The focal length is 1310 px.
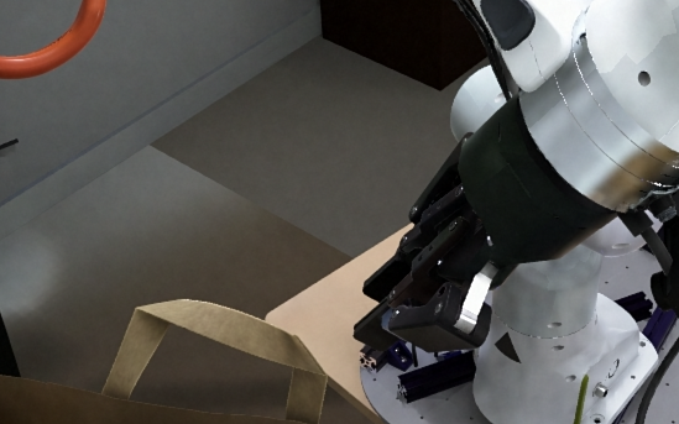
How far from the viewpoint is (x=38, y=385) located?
2.503 feet

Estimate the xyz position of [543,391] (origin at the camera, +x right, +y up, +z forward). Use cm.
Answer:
(21.8, -19.1, 138.1)

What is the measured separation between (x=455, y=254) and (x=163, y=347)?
2.06m

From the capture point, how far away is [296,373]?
0.71 metres

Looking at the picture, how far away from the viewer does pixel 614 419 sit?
1428mm

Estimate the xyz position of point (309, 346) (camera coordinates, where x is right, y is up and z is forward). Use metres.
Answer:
(-0.036, -0.164, 1.588)

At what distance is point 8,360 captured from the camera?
6.510 ft

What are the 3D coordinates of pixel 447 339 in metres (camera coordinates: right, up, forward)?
(0.052, -0.061, 0.627)

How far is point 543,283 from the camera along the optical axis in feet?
4.23

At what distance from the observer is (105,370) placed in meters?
2.60

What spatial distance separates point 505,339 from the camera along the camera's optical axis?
1.36m

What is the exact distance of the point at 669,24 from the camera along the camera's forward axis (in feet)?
1.69

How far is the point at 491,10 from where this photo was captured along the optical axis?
1.940ft
